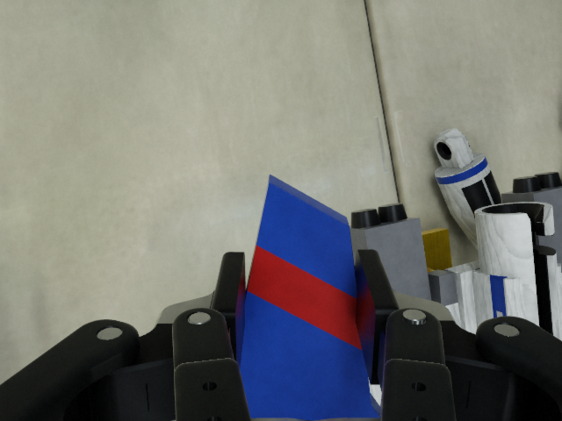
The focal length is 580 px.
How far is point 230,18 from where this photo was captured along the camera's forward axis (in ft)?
1.147

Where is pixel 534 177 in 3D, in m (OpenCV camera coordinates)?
(0.145, -0.019, 0.329)

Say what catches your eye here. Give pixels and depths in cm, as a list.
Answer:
- nose (454, 152): 38.7 cm

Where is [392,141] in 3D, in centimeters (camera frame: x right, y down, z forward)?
(7.8, -4.8, 40.4)

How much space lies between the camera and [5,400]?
101 millimetres

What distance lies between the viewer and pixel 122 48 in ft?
1.072

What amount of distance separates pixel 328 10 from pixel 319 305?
0.851 feet

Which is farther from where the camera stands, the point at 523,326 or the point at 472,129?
the point at 472,129

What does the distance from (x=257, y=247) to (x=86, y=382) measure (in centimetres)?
6.5

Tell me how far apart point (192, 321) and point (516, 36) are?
0.398 m

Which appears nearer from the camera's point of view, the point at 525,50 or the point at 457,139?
the point at 457,139

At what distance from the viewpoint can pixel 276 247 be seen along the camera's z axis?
0.163 m

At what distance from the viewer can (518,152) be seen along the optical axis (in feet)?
1.455

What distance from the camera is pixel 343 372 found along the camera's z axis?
0.584 ft

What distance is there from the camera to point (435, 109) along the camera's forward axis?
412mm

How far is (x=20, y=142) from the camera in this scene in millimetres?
310

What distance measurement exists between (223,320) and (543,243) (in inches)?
10.02

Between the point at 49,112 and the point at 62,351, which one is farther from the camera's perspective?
the point at 49,112
